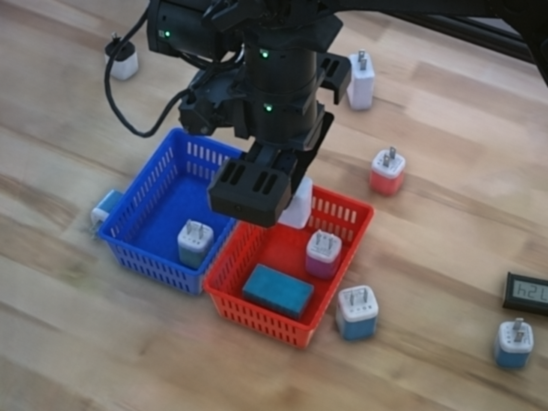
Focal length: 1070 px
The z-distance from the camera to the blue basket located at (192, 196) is 109.1 cm.
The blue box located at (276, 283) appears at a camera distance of 100.7 cm.
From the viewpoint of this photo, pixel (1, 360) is 97.4 cm away.
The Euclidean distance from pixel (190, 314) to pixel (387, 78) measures 37.4 cm.
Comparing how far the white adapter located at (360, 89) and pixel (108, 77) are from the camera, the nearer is pixel (108, 77).
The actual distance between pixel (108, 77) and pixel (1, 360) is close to 27.5 cm.
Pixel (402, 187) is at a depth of 110.4 cm.
